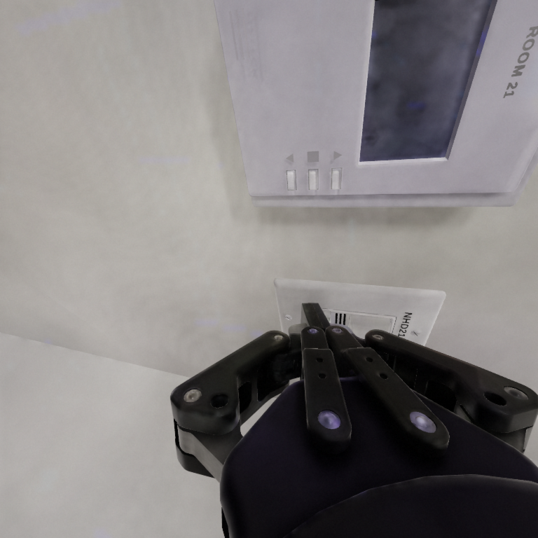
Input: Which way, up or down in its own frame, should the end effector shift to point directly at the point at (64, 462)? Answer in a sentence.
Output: The gripper should go down.
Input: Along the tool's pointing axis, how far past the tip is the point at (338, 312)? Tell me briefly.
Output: Still 16 mm.
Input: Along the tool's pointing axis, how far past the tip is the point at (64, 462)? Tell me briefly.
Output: Still 80 mm.
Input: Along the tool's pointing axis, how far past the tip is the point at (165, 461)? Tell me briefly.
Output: Still 69 mm.
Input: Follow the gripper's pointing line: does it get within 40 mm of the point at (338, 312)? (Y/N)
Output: Y
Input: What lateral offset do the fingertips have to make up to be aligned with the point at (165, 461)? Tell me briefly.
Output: Looks like 151 mm left.
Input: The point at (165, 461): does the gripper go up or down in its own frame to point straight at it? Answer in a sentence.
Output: Shift down.
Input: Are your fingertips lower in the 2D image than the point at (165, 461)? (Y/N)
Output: N.
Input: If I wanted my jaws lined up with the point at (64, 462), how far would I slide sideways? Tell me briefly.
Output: Just about 284 mm left.
